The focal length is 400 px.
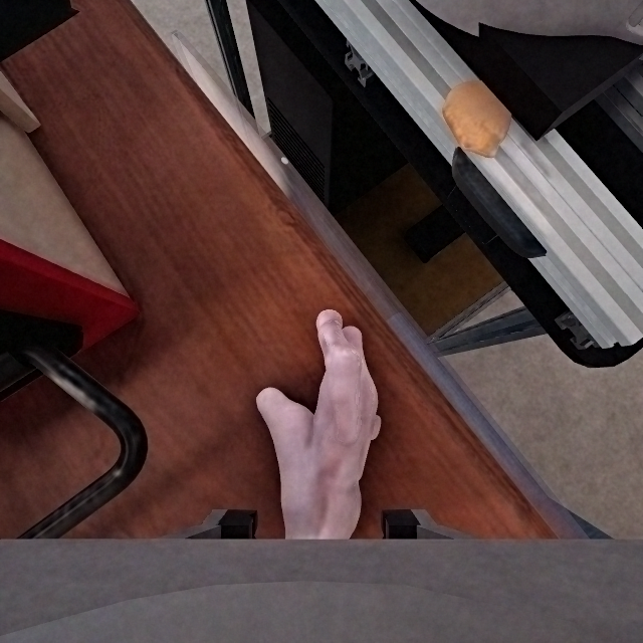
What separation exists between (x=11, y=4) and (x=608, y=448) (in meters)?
1.030

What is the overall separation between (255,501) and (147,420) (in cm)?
5.6

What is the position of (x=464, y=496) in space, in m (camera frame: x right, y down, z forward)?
(0.058, 0.071, 0.164)

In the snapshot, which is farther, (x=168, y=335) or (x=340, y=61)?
(x=340, y=61)

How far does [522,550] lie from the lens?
3.18 inches

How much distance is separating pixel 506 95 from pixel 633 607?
18.3cm

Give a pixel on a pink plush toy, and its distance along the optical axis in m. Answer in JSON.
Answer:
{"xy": [341, 421], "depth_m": 0.141}

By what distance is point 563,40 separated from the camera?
0.162m

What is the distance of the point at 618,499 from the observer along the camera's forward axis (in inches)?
31.15

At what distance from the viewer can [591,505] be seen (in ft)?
2.590

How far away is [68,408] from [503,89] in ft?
0.749

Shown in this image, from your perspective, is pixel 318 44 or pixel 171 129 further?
pixel 318 44

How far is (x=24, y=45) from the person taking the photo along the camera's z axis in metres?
0.194

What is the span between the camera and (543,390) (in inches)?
32.39

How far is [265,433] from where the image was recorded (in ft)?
0.548

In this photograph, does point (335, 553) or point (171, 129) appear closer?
point (335, 553)

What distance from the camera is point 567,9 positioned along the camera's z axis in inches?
6.02

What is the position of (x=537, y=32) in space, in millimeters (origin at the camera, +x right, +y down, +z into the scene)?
(86, -115, 161)
